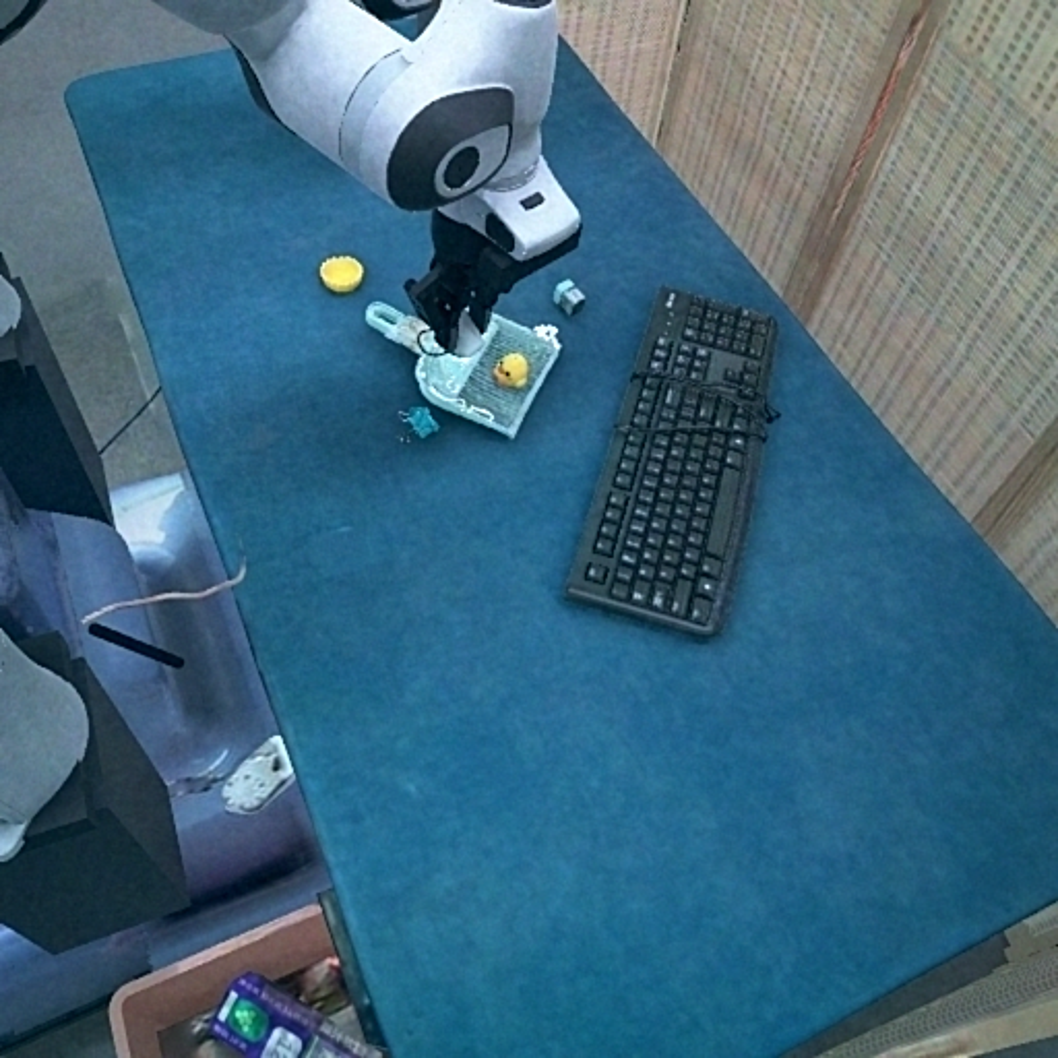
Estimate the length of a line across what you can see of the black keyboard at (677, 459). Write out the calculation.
Actual size ≈ 15.5 cm
Edge pixels: (611, 441), (758, 482)
Apparent size = √((758 − 611)² + (482 − 441)²) = 153 px
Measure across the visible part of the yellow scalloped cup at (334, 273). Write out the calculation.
Actual size ≈ 4.6 cm
Edge pixels: (320, 273), (361, 273)
Apparent size = 361 − 320 = 41 px
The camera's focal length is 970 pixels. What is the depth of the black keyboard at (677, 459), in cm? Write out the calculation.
Distance = focal length × actual size / apparent size = 970 × 15.5 / 153 = 98.3 cm
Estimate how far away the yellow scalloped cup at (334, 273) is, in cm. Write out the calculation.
Distance = focal length × actual size / apparent size = 970 × 4.6 / 41 = 108.8 cm
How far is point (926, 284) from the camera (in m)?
1.367
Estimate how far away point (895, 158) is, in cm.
135.4
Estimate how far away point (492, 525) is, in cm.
95.0
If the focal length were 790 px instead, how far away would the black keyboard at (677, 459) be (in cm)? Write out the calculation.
Distance = focal length × actual size / apparent size = 790 × 15.5 / 153 = 80.0 cm
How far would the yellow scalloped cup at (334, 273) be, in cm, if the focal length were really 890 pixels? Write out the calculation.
Distance = focal length × actual size / apparent size = 890 × 4.6 / 41 = 99.9 cm
